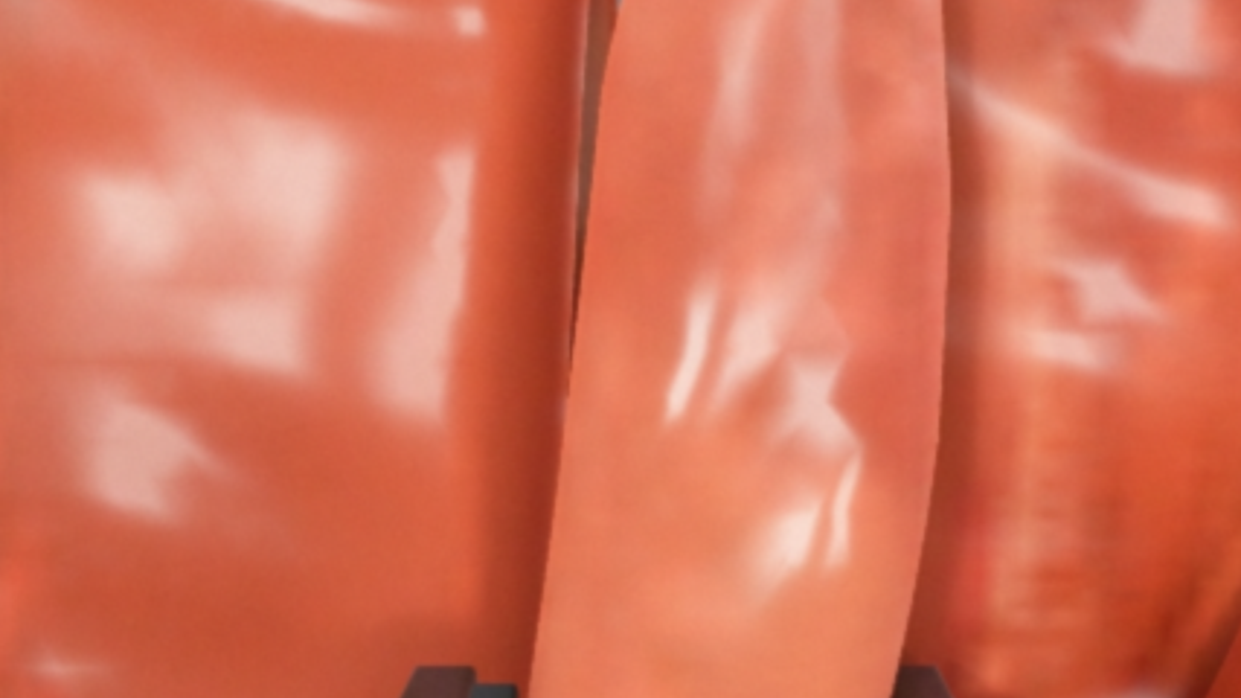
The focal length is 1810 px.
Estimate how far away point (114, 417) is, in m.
0.14
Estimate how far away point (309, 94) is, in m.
0.14
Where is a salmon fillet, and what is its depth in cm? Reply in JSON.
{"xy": [667, 629], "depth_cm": 10.6}
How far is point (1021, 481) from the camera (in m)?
0.13
